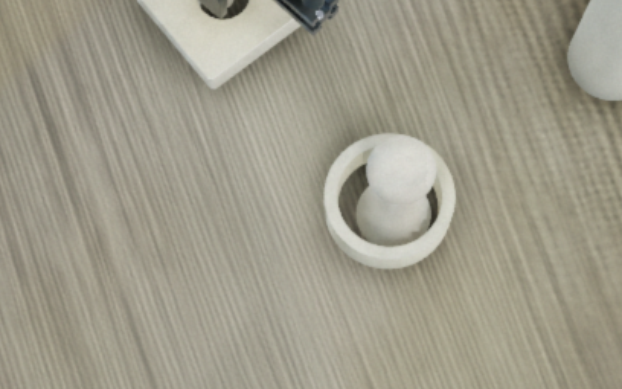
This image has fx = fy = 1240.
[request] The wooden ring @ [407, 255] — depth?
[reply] ~38.5 cm
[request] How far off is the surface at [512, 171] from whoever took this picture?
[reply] ~40.8 cm
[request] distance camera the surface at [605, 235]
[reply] ~40.2 cm
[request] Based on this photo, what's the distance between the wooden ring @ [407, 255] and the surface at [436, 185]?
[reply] ~2.8 cm
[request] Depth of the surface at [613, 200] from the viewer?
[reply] ~40.5 cm
